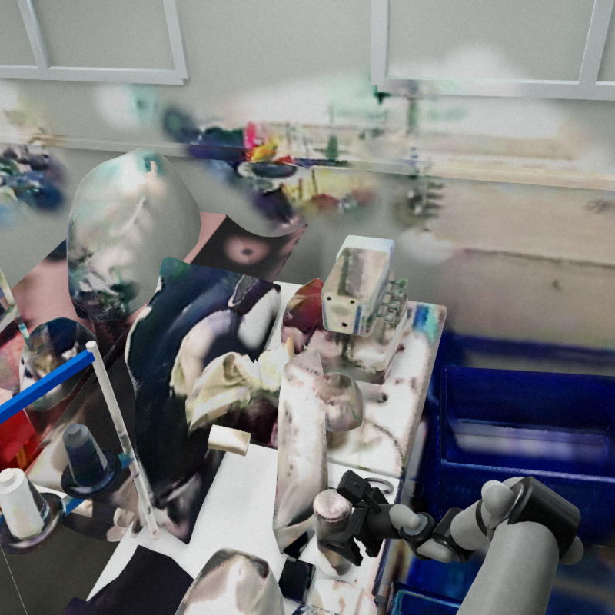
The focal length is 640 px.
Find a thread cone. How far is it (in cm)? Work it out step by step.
Position in the image: (27, 510)
Endpoints: (2, 510), (40, 495)
Apparent span = √((40 − 2)² + (510 − 495)²) = 41 px
Physical span ≈ 6.1 cm
Distance from the camera = focal length × physical span ÷ apparent span = 640 × 6.1 ÷ 41 = 95.2 cm
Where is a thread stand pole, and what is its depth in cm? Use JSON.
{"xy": [91, 344], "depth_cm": 101.8}
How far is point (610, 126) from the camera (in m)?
1.905
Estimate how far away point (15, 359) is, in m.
1.837
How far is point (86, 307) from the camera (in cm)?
191.3
